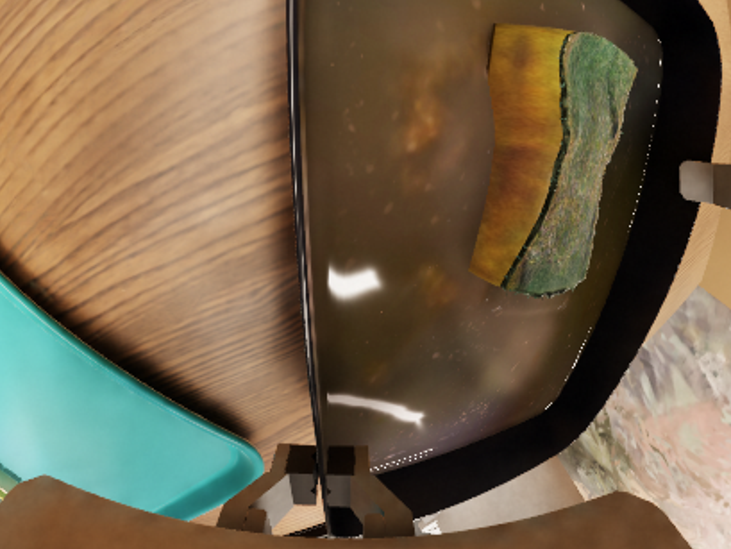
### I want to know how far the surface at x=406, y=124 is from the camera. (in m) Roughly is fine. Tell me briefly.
I'd estimate 0.09 m.

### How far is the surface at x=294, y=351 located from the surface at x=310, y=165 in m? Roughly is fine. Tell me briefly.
approx 0.11 m

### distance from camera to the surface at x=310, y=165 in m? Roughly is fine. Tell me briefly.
Around 0.08 m.

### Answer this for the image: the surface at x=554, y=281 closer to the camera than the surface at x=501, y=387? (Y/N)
Y.

